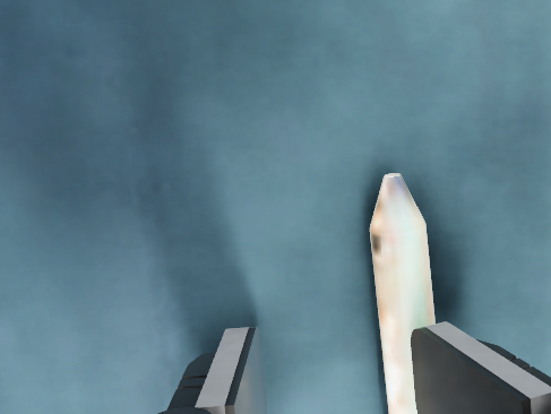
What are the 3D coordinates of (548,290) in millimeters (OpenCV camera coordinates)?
(61, 18, 154)

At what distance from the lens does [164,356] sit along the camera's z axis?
0.16 metres

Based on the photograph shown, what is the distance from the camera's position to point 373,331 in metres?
0.16

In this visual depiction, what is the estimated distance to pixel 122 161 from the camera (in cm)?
15.3

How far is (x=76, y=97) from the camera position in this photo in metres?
0.15

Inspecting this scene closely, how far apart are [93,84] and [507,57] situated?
90 mm

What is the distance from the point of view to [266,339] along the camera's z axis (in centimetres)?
16.0

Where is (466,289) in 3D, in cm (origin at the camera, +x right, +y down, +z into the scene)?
(4.3, 1.8, 15.5)

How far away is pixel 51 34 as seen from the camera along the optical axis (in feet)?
0.48

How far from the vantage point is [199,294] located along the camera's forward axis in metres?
0.16

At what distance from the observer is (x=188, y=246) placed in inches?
6.15

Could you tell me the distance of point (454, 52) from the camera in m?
0.14

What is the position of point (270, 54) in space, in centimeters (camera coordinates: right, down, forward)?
(-0.1, -3.3, 14.6)
